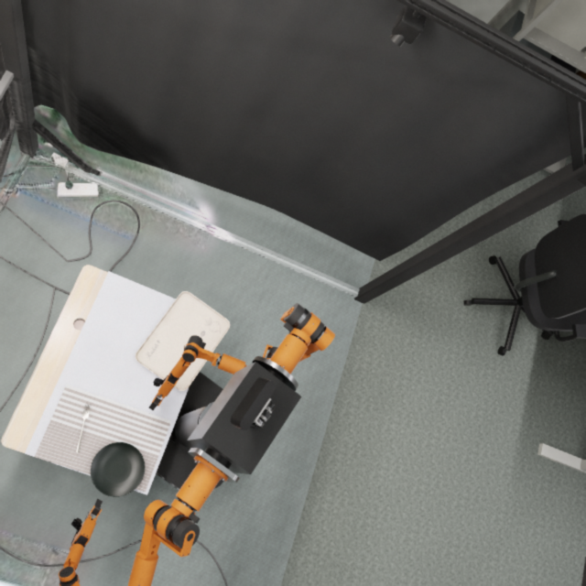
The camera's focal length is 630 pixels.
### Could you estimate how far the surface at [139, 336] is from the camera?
266 centimeters

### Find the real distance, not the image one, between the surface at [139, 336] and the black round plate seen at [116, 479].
58 centimeters

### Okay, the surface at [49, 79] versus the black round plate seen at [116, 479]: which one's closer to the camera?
The black round plate seen at [116, 479]

